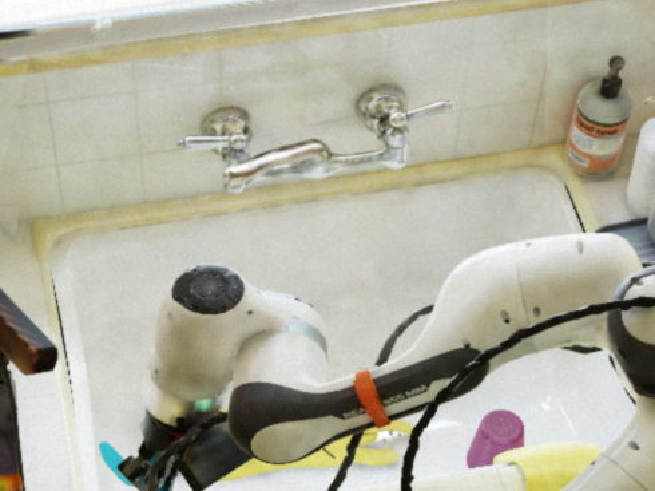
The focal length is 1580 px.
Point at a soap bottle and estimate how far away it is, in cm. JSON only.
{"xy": [598, 158], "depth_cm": 213.7}
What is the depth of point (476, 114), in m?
2.12
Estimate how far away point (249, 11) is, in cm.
189.1
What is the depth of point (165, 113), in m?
2.01
